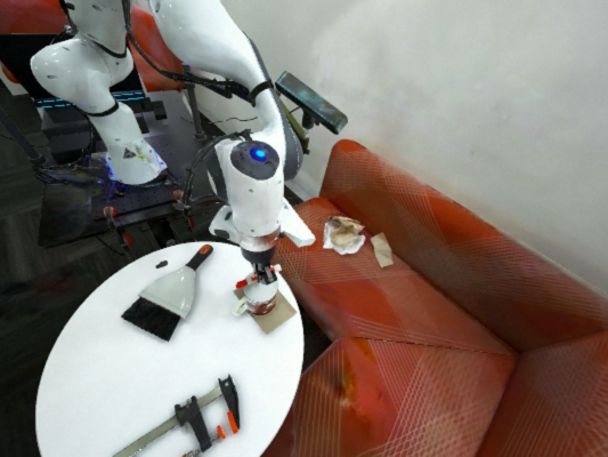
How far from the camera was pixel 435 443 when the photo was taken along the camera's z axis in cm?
75.7

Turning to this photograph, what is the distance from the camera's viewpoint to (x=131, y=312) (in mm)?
587

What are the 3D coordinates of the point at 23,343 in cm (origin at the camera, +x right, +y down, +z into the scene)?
(-139.1, 56.4, 107.8)

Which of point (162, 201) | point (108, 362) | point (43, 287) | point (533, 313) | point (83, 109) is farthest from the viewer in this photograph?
point (43, 287)

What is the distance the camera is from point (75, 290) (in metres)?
1.27

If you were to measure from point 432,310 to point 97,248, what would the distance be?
1945 mm

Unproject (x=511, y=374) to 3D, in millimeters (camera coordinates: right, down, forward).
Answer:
(767, 543, 943)

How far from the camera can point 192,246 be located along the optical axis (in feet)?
2.49

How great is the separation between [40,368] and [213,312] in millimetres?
1150

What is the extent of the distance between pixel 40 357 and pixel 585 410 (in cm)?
201.8

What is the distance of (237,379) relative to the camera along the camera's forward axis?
54.8cm

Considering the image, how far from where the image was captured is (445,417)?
810 mm

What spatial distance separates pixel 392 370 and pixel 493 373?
39.1 centimetres

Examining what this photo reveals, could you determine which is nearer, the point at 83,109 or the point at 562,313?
the point at 83,109

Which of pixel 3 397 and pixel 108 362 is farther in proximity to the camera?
pixel 3 397

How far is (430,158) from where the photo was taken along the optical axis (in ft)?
3.79

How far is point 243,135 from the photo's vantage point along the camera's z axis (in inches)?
15.76
